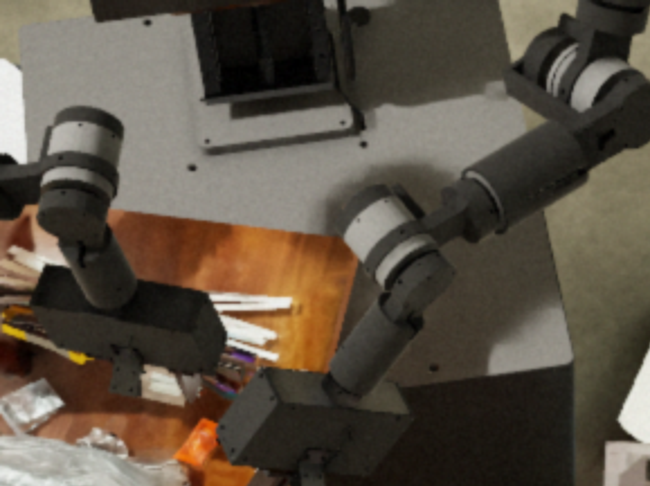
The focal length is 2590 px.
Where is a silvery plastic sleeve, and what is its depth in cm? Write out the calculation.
Location: (30, 412)
Endpoints: (6, 421), (51, 388)
Apparent span = √((51 − 6)² + (421 − 388)²) = 56 px
Actual span ≈ 5.3 cm
Depth = focal length × actual span ÷ apparent span = 2590 × 5.3 ÷ 56 = 245.1 cm
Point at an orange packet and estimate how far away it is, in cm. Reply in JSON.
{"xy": [194, 448], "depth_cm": 241.4}
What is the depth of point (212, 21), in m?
2.75
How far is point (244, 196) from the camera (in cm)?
278.3
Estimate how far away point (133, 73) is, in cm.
288.6
